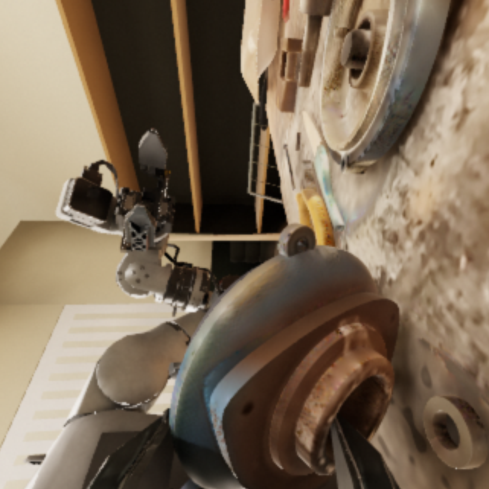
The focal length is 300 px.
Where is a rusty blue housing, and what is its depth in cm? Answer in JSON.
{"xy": [265, 434], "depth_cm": 8.9}
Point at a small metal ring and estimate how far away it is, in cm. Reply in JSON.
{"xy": [445, 447], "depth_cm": 10.5}
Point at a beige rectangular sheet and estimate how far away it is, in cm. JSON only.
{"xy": [252, 60], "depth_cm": 47.6}
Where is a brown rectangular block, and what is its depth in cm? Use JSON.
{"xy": [288, 57], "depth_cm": 35.3}
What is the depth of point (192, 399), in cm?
8.5
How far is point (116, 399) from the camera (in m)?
0.274
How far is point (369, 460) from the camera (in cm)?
7.3
